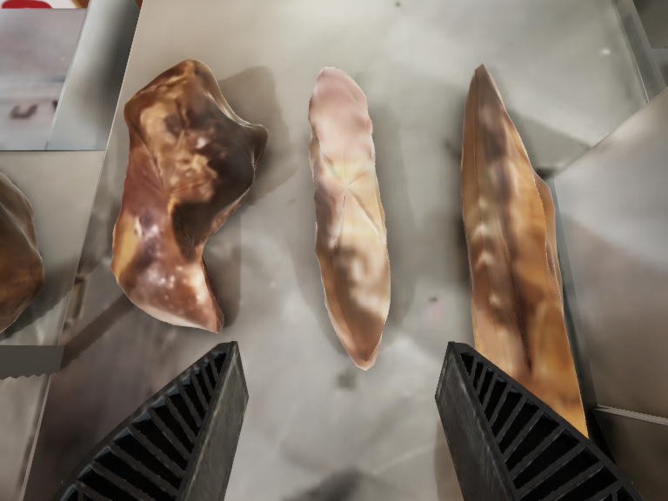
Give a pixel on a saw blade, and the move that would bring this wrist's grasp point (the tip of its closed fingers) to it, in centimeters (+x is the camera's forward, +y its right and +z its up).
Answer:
(43, 359), offset (7.1, -16.6, -2.7)

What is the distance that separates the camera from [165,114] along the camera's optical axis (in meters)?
0.179

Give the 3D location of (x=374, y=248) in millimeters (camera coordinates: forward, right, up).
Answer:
(178, 23, 1)

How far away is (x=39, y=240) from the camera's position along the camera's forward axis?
0.676 feet

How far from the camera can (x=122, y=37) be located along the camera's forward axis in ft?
1.258

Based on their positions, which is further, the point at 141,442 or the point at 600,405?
the point at 600,405

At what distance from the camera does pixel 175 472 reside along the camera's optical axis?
63mm

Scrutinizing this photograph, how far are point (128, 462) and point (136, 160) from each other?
0.159 m

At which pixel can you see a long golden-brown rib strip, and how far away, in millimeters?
(501, 294), 169 millimeters

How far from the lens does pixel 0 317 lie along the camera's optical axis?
6.77 inches

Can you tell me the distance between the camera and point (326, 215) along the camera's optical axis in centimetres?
17.7

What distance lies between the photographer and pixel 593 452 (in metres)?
0.065

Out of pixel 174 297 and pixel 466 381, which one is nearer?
pixel 466 381

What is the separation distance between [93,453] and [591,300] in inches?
8.93

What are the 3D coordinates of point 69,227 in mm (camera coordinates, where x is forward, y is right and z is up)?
(209, -173, 15)

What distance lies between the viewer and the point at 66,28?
1.341 ft

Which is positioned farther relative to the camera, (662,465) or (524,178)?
(524,178)

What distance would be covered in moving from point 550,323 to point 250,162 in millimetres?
185

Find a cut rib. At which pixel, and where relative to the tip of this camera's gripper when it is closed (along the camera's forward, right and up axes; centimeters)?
(350, 169), offset (8.6, 0.1, 8.0)

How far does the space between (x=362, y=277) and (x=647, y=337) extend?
13.4 centimetres
